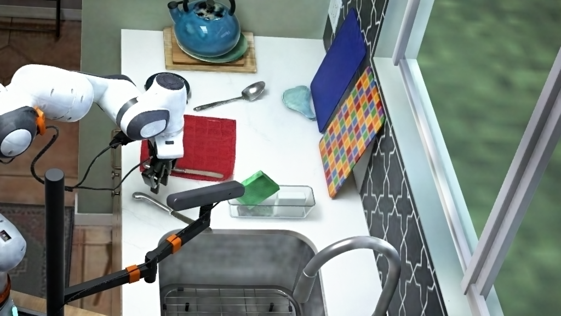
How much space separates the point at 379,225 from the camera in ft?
8.59

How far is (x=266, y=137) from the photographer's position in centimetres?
292.6

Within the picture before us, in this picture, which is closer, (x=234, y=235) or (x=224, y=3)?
(x=234, y=235)

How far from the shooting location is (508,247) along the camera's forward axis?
2001 mm

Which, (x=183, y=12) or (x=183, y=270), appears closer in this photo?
(x=183, y=270)

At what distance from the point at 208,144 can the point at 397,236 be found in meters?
0.67

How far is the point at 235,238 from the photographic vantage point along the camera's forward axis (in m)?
2.68

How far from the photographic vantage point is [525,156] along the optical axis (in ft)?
6.14

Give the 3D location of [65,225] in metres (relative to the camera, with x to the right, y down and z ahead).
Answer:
(-0.801, 0.250, 3.773)

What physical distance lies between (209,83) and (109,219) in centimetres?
94.9

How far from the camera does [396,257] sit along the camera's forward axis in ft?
7.19

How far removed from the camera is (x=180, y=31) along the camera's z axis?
3057mm

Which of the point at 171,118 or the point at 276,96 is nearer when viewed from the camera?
the point at 171,118

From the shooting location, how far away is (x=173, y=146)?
2.44m

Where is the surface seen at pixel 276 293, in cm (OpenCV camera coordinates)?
(-1.0, 37.7, 282.6)

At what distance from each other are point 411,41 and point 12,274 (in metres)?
1.72

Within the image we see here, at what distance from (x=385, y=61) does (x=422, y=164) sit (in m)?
0.40
